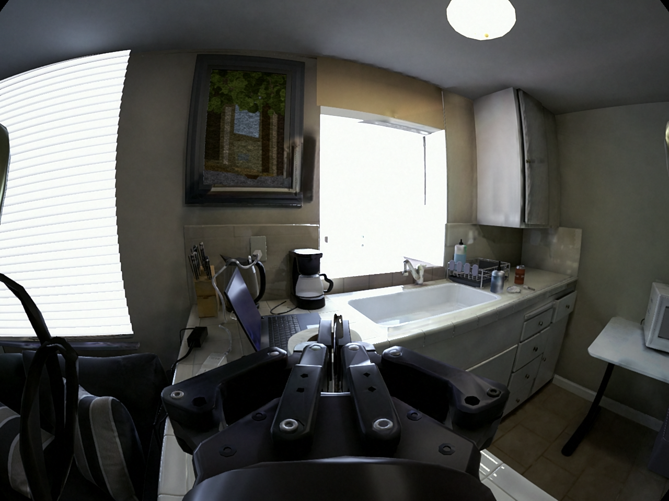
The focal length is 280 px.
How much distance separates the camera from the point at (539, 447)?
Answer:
about 111.2 centimeters
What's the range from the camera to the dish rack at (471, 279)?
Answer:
about 165.3 centimeters
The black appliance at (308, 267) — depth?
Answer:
about 119.3 centimeters
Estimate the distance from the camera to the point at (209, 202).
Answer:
about 117.4 centimeters
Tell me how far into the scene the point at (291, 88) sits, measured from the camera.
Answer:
about 122.3 centimeters
